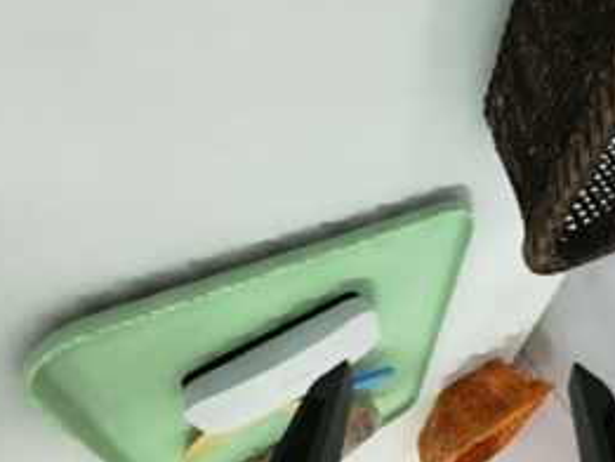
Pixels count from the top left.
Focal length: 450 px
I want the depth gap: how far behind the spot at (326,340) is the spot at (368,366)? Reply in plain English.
I'd say 5.1 inches.
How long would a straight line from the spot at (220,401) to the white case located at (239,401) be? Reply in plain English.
About 0.5 inches, straight-line.
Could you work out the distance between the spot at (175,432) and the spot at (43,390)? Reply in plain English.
Straight line: 4.8 inches.
